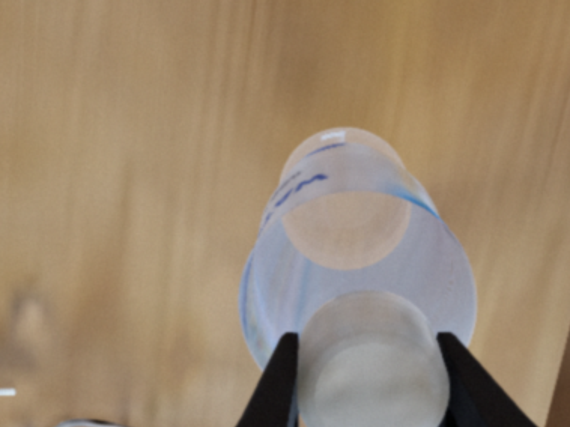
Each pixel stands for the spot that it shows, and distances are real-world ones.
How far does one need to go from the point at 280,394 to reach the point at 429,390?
0.095ft

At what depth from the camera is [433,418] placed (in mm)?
112

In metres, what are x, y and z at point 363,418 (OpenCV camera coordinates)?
(0.015, 0.038, 0.113)

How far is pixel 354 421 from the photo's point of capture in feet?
0.371

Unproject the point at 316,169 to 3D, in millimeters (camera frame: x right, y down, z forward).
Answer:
(10, -14, 187)

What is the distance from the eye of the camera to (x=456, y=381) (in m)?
0.107

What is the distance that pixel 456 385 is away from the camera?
0.351 feet

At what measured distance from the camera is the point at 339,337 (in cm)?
11.0

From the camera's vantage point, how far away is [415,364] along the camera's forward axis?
4.31 inches

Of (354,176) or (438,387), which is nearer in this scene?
(438,387)

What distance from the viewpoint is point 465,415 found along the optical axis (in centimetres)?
10.2

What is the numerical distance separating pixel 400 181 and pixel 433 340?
6.9 centimetres

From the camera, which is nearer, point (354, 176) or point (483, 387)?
point (483, 387)

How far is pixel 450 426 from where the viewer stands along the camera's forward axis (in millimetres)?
116

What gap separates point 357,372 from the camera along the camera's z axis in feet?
0.363

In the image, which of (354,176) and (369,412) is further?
(354,176)

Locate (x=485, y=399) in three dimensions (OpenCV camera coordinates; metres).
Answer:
(0.033, 0.030, 0.098)
